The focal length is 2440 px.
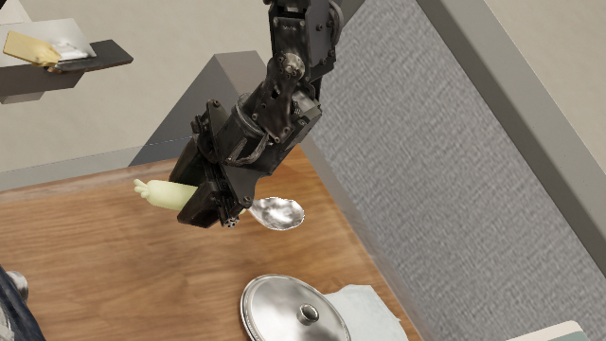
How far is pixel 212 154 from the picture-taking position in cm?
177.6

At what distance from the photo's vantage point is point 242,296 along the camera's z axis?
1.837 metres

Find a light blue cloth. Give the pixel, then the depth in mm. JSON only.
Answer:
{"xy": [375, 324], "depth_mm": 1900}

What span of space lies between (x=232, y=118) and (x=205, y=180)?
51 millimetres

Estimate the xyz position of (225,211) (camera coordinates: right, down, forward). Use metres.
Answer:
(-0.056, 0.030, 1.764)

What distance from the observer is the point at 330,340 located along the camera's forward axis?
72.76 inches

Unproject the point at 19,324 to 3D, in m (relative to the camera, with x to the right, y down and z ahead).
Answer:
(-0.191, 0.103, 1.637)

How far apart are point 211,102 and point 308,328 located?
0.186m

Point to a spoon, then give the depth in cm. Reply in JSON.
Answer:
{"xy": [288, 219], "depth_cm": 186.5}

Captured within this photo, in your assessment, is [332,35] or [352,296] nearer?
[332,35]

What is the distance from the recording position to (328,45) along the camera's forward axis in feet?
5.611

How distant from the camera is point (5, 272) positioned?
1.660 metres

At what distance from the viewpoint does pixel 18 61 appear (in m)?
1.876

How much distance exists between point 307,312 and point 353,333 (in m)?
0.059

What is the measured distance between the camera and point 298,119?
1.719 meters

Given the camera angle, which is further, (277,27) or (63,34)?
(63,34)

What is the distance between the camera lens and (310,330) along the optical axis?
1838mm
